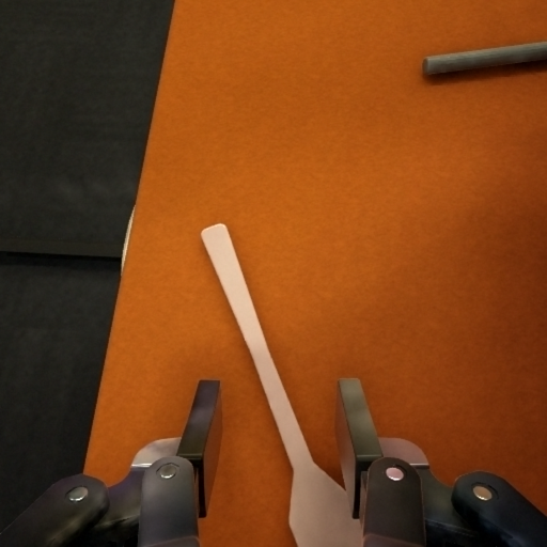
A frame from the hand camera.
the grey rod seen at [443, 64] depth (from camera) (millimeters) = 211
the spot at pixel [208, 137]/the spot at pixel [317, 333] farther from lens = spot at pixel [208, 137]
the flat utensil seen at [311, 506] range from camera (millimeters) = 153
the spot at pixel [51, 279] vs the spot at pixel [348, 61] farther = spot at pixel [51, 279]
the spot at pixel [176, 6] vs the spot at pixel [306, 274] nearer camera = spot at pixel [306, 274]
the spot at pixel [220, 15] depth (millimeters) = 231
